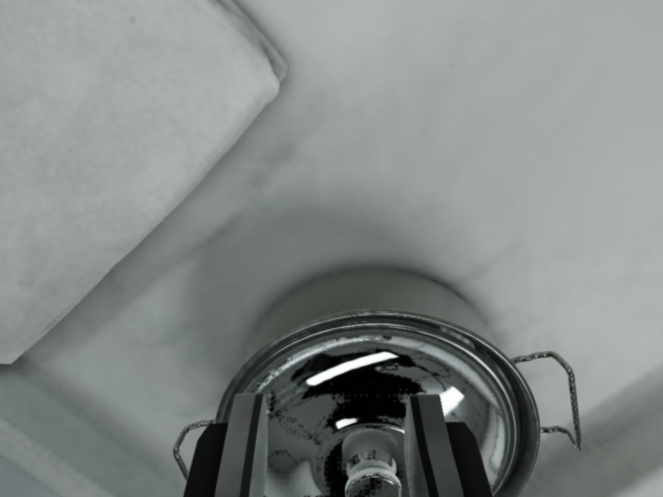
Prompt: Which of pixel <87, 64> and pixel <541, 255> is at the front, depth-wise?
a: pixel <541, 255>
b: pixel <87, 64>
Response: b

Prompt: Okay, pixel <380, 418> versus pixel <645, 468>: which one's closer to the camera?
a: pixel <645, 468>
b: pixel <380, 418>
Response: b

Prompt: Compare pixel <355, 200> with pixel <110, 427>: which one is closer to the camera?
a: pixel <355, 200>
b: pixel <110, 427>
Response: a

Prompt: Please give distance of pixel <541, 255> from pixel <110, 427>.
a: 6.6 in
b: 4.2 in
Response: a

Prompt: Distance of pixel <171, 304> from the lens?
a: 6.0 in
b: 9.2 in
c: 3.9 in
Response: b

